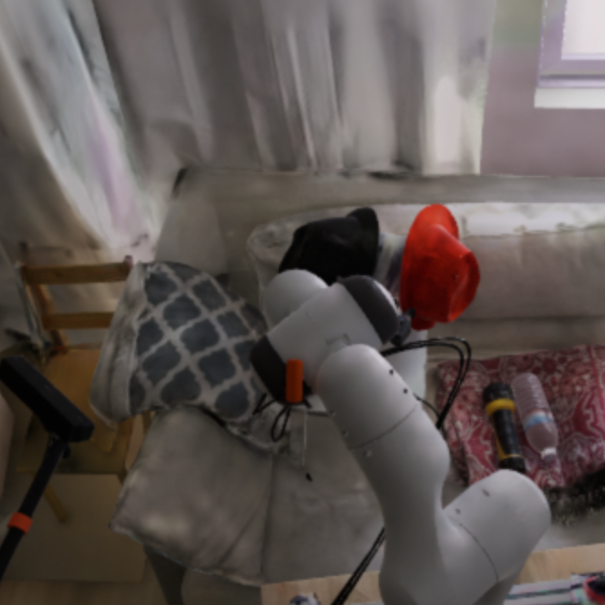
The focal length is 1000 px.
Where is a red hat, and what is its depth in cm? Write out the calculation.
Location: (448, 276)
Edges: (435, 322), (447, 208)
Size in pixels = √((447 - 435)² + (322 - 208)²) = 115 px
Physical size ≈ 23.0 cm
Depth = focal length · physical size / size in pixels = 1000 · 23.0 / 115 = 200.0 cm
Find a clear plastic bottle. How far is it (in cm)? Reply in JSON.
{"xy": [547, 430], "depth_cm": 204.7}
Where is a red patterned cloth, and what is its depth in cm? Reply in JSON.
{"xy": [600, 442], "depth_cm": 198.0}
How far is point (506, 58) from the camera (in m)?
2.15
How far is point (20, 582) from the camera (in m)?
2.63
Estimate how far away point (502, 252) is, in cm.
214.8
